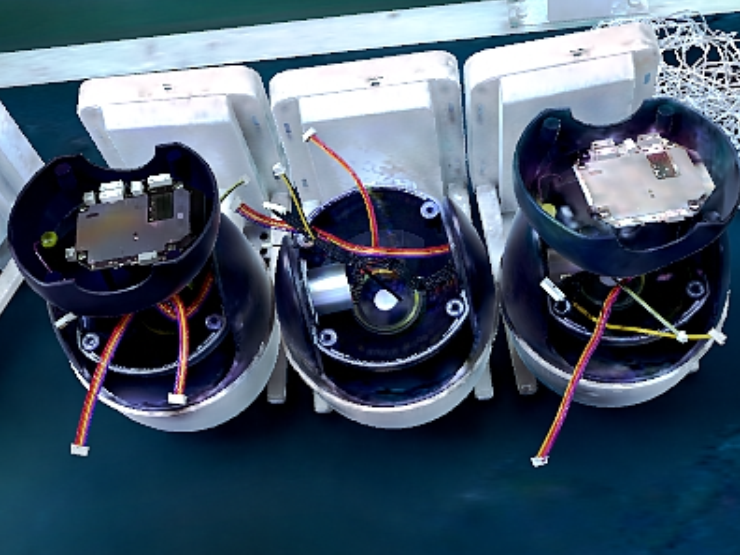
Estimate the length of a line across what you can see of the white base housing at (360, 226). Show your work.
Real size ≈ 20.5 cm
Endpoints: (331, 65), (396, 427)
Apparent size = √((396 − 331)² + (427 − 65)²) = 368 px
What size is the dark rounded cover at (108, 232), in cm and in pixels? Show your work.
Real size ≈ 10.6 cm
Endpoints: (7, 244), (220, 220)
Apparent size = √((220 − 7)² + (244 − 220)²) = 214 px
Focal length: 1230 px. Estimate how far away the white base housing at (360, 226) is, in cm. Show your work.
Distance from the camera = focal length × real size ÷ apparent size = 1230 × 20.5 ÷ 368 = 68.5 cm
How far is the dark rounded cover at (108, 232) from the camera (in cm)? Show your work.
Distance from the camera = focal length × real size ÷ apparent size = 1230 × 10.6 ÷ 214 = 60.9 cm
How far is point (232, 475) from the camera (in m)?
0.727
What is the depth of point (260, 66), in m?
0.940
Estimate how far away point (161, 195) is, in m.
0.614
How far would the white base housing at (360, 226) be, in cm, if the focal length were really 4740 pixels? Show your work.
Distance from the camera = focal length × real size ÷ apparent size = 4740 × 20.5 ÷ 368 = 264.0 cm
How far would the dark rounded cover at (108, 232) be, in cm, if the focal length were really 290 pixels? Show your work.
Distance from the camera = focal length × real size ÷ apparent size = 290 × 10.6 ÷ 214 = 14.4 cm
